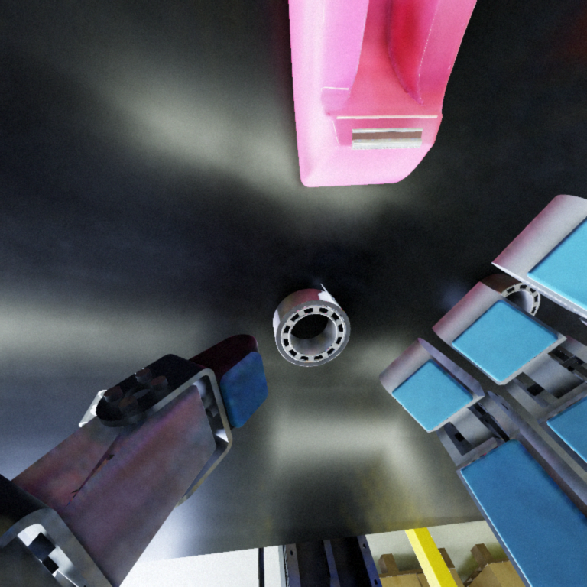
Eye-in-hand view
Query: Is the tape roll near (306, 306) farther from the camera than the point at (507, 494), or is it the other way around?
Result: tape roll near (306, 306)
Query: Please tell me whether the point at (335, 445) or the point at (325, 233) is farther from the camera.
Result: point at (335, 445)
Query: Between the point at (173, 529) and the point at (364, 75), what's the distance? In inches, please. No need to be exact. Leave out the unit.
Result: 13
Query: Where along the depth axis is the point at (364, 75), counting from the camera? In inches, please. No need to be exact. Leave out the unit.
Result: 4
Query: What's the camera depth reading for the point at (161, 7)? In inches, please. No need to be exact. Leave out the unit.
Result: 3
